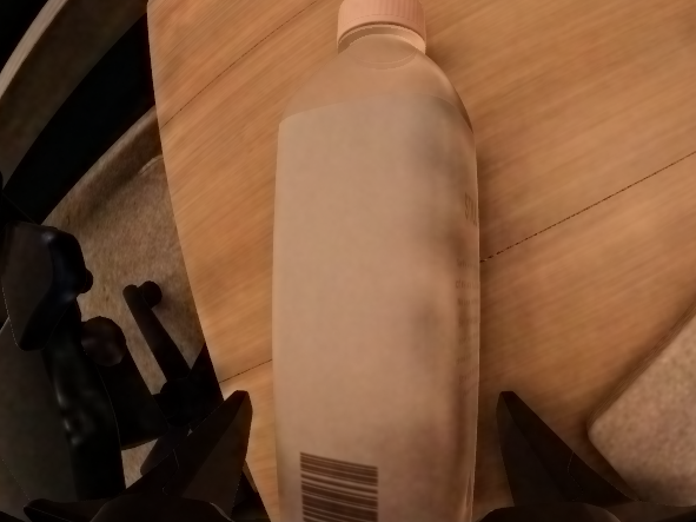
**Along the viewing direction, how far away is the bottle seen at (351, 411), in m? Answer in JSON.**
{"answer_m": 0.106}

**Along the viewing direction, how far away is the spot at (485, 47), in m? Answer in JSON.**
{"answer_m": 0.153}

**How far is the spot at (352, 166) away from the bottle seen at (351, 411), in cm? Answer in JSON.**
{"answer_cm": 6.3}

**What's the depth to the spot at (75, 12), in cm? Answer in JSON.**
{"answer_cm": 45.8}

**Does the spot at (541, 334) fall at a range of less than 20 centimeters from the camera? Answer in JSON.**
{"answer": true}

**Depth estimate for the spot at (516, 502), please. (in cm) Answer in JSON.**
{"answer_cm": 10.9}

